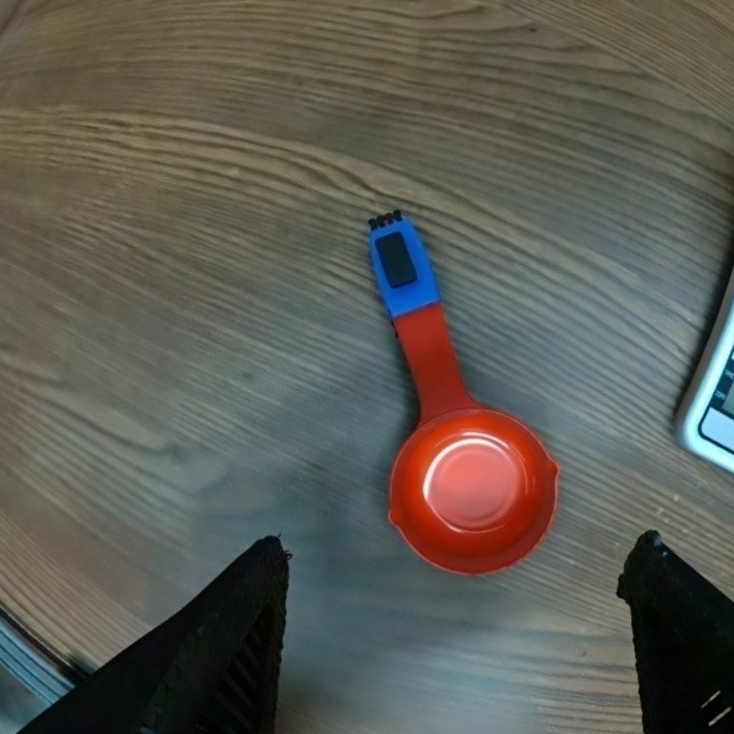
estimated depth of the red scoop at <486, 484> = 18.5 cm
depth at the surface at <409, 574> = 19.6 cm
3D dist the surface at <324, 336> to the surface at <303, 243> = 4.6 cm
the surface at <587, 688> observed depth = 17.7 cm
distance from camera to the surface at <534, 708> = 18.3 cm
camera depth of the surface at <324, 336> = 20.4 cm
